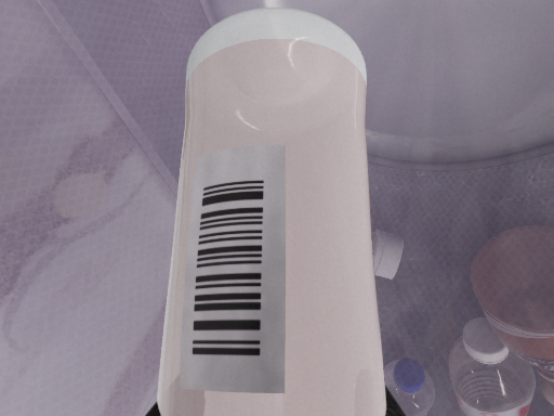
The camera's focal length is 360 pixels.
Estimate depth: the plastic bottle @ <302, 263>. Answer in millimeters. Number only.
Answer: 72
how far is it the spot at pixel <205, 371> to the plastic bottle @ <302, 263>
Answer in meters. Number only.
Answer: 0.027
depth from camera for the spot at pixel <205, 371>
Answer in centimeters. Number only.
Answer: 6.8
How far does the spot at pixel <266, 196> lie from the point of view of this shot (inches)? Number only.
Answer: 3.0
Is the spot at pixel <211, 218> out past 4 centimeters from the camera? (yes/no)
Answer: Yes.
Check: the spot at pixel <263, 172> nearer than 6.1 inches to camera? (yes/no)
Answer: Yes.
